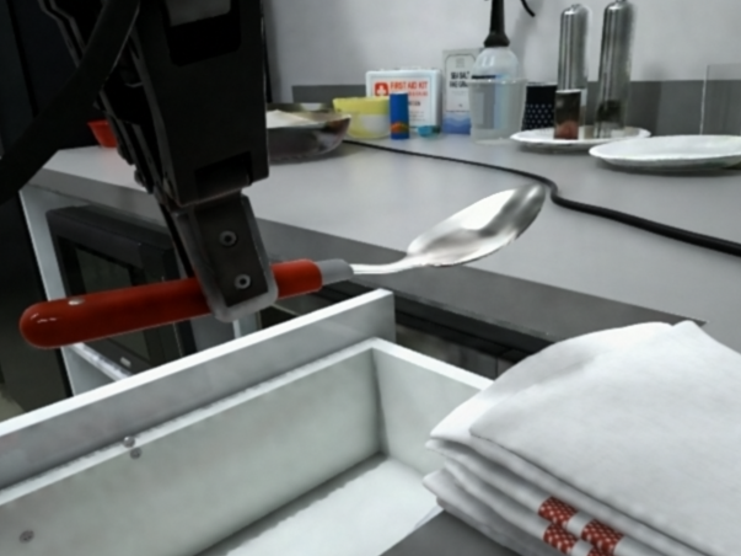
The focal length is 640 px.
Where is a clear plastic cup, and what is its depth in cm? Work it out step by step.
Location: (489, 101)
Opposite edges: (497, 77), (497, 144)
Apparent size = 144 - 77 = 67 px
Physical size ~ 11.4 cm
Depth = focal length * physical size / apparent size = 640 * 11.4 / 67 = 108.9 cm
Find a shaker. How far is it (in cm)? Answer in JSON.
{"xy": [618, 39], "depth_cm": 102.3}
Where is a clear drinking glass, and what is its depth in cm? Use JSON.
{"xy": [721, 80], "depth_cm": 97.1}
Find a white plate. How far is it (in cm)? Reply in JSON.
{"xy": [650, 154], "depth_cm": 98.0}
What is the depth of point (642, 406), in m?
0.237
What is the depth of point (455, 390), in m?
0.501
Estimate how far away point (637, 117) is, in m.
1.161
